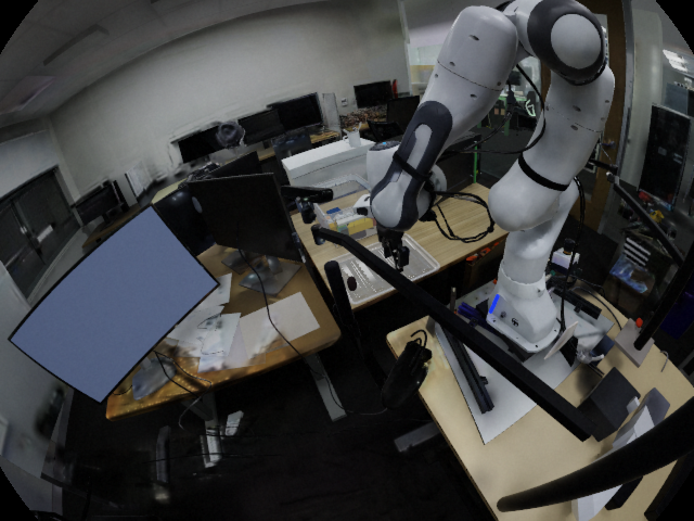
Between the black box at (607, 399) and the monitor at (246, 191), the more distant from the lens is the monitor.
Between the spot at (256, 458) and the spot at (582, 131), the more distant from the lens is the spot at (256, 458).
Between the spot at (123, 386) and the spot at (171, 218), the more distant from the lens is the spot at (171, 218).
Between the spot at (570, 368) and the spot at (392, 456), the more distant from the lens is the spot at (392, 456).
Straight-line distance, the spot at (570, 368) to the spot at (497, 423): 250 mm.
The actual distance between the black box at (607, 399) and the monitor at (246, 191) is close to 1145 mm.
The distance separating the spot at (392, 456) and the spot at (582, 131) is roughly 1444 mm.
